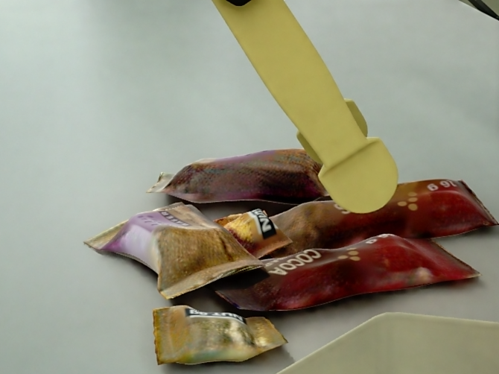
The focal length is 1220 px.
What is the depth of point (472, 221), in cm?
48.1
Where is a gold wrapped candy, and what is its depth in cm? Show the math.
Location: (205, 334)
Edge pixels: (154, 335), (279, 332)
Size in pixels = √((279 - 154)² + (335 - 332)²) = 125 px
Actual size ≈ 4.2 cm
Depth = focal length · actual size / size in pixels = 1220 · 4.2 / 125 = 41.0 cm
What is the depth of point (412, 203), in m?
0.481
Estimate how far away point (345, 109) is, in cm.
33.8
